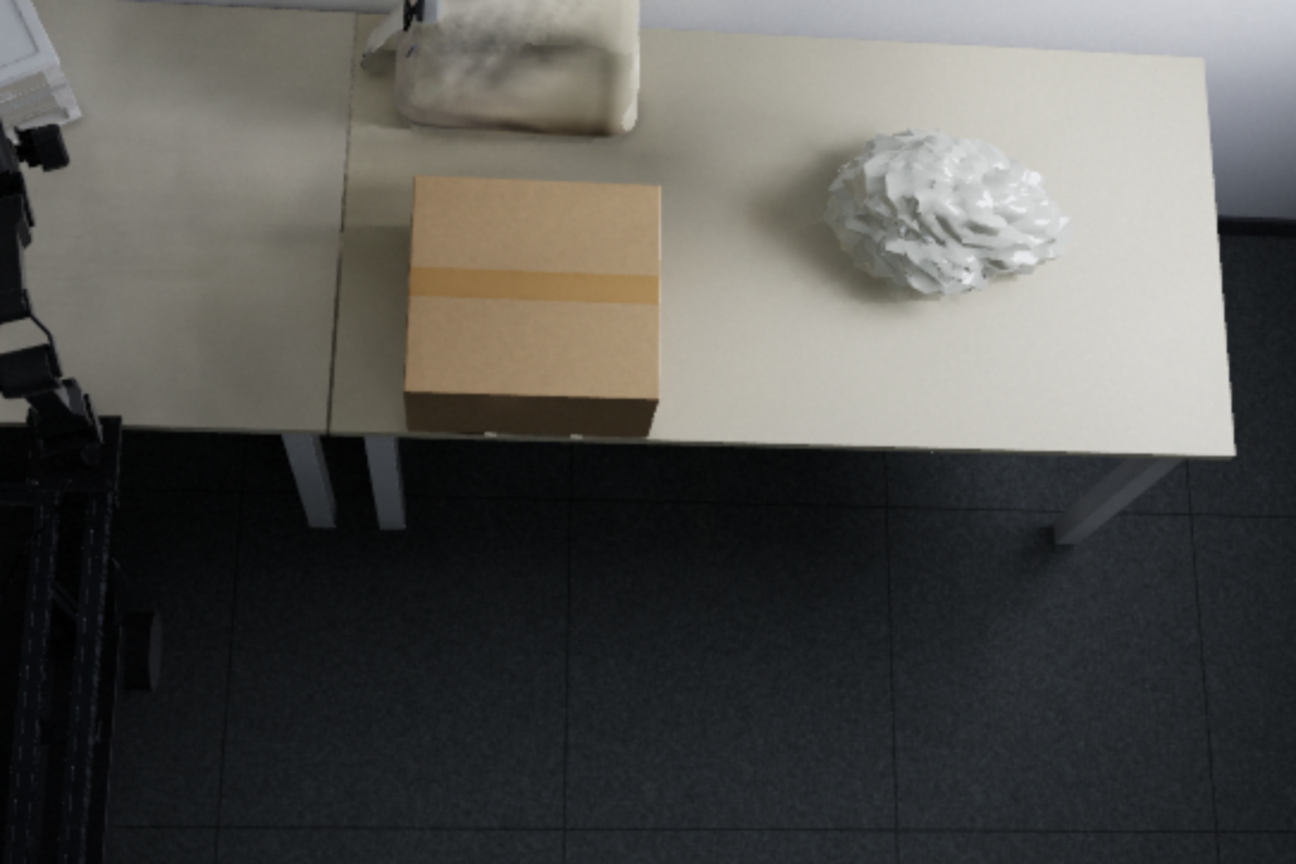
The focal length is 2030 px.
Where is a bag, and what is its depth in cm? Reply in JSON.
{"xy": [554, 65], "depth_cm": 300.0}
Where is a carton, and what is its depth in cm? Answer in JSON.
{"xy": [547, 337], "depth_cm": 288.0}
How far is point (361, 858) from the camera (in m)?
3.53
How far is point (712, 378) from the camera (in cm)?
310.4
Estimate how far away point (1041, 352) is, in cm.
318.7
